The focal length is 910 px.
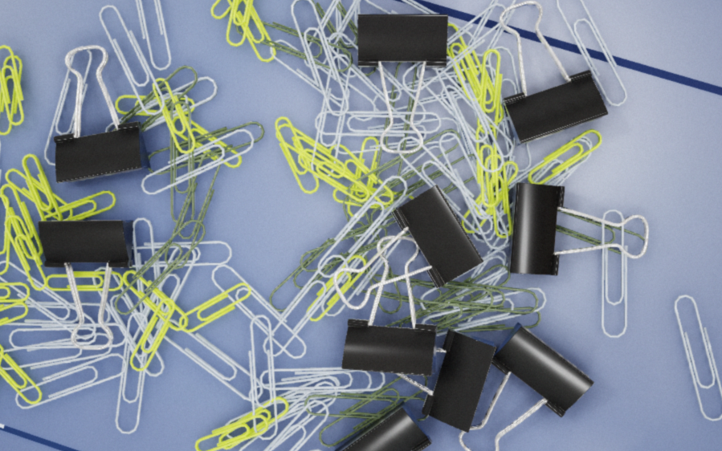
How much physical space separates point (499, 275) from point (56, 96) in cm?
18.0

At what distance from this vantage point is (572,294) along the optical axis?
0.334m

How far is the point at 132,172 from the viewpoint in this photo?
0.346 metres

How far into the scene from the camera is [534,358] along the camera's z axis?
0.324 metres

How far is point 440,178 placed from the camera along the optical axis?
337 mm

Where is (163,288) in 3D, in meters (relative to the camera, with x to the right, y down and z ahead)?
(-0.075, 0.024, 0.346)

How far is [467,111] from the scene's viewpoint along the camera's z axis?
0.336 m

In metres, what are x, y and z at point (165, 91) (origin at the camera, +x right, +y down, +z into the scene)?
(-0.074, -0.051, 0.345)

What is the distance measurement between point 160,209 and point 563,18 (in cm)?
16.5

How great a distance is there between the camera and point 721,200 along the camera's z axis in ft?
1.080

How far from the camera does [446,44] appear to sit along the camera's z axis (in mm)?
326

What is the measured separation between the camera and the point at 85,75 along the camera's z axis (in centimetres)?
34.5

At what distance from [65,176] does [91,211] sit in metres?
0.019

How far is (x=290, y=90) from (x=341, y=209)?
49 mm

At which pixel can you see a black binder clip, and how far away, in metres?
(460, 363), 0.328 metres
